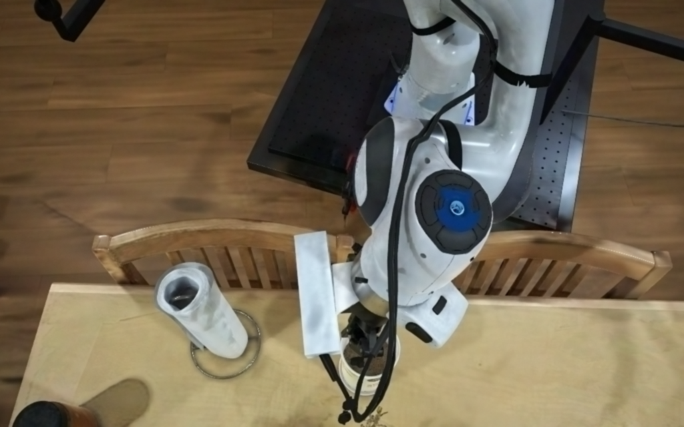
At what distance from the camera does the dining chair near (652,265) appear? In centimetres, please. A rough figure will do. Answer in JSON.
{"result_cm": 89}

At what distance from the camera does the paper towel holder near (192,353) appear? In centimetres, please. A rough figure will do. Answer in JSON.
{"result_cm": 91}

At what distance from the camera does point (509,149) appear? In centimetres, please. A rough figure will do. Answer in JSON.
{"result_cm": 49}

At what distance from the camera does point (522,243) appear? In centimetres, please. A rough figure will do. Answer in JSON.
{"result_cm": 90}

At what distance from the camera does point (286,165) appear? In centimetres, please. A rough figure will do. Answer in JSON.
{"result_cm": 106}

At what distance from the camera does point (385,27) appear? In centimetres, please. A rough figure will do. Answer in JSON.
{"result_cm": 121}

